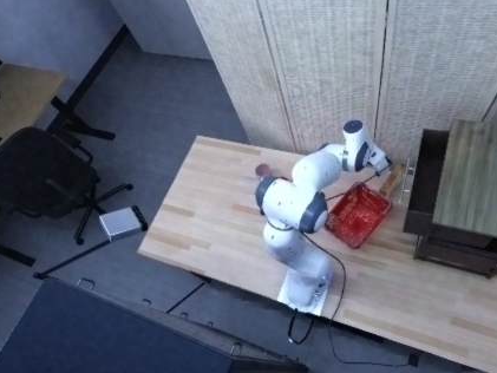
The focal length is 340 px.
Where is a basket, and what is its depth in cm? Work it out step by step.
Pixel: (354, 228)
Edges: (337, 239), (375, 191)
Apparent size = √((375 - 337)² + (239 - 191)²) = 61 px
True size ≈ 28.2 cm
Depth = focal length · true size / apparent size = 340 · 28.2 / 61 = 157.2 cm
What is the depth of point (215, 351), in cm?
80.3
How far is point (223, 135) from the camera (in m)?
3.045
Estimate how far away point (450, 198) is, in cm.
109.3
